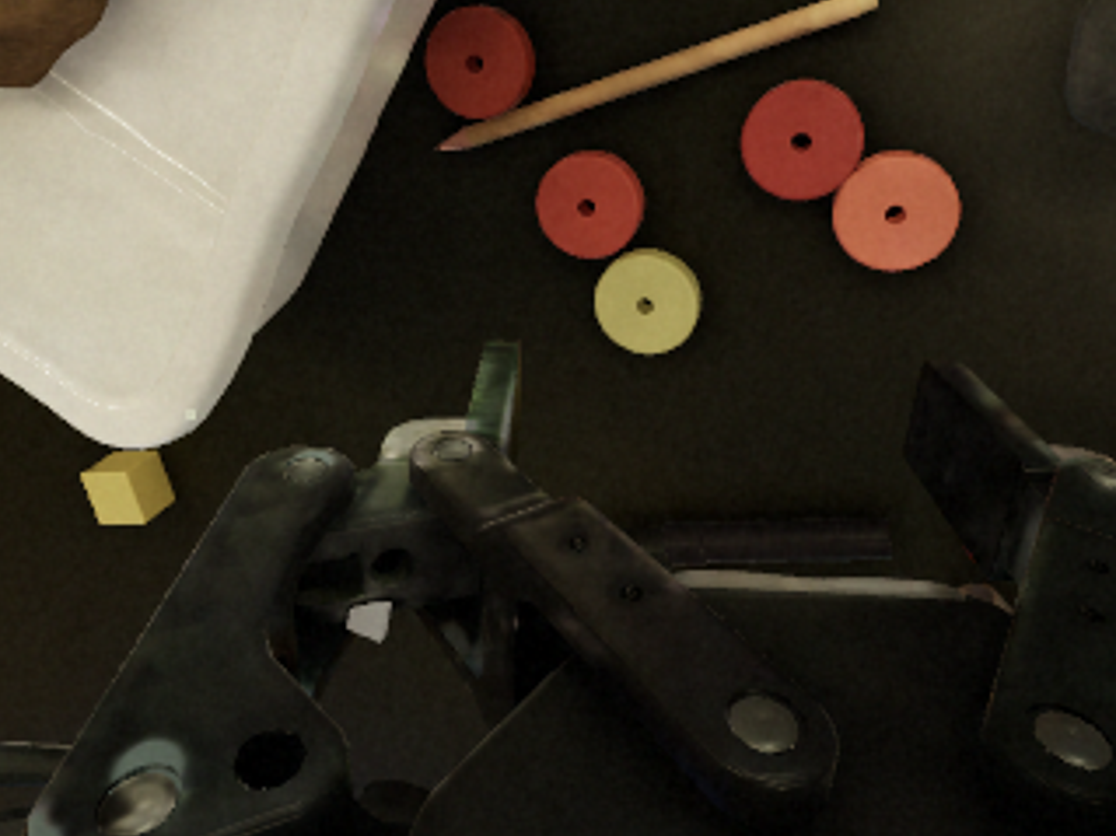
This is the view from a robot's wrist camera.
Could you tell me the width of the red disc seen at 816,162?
roughly 37 mm
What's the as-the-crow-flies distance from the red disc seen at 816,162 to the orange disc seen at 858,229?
roughly 25 mm
